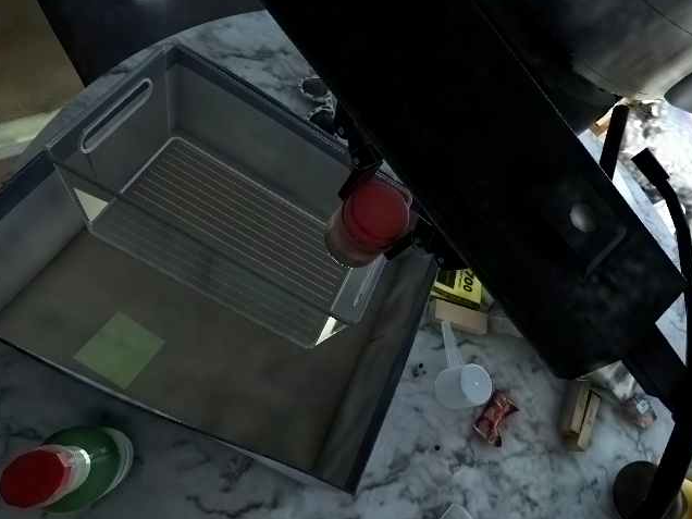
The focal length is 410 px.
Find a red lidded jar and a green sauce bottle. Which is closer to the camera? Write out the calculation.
Red lidded jar: pixel (338, 243), depth ≈ 28.9 cm
Green sauce bottle: pixel (89, 481), depth ≈ 24.0 cm
Depths: 24.0 < 28.9
Closer to the camera: green sauce bottle
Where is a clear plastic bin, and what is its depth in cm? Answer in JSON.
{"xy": [243, 163], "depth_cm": 45.2}
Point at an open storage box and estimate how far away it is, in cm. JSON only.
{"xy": [107, 303], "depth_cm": 37.3}
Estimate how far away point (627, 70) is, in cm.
11.8
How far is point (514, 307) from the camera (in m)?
0.10
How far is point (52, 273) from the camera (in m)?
0.36
